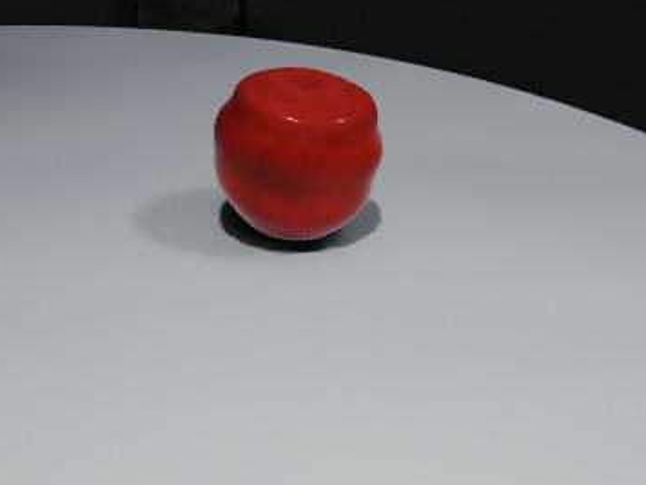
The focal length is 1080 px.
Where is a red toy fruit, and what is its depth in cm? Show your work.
Position in the image: (296, 142)
Edges: (298, 67), (298, 239)
Apparent size = 239 - 67 = 172 px
True size ≈ 7.7 cm
Depth = focal length × true size / apparent size = 1080 × 7.7 / 172 = 48.3 cm
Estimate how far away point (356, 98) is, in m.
0.469
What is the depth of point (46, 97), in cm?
68.9
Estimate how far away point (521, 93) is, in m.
0.681
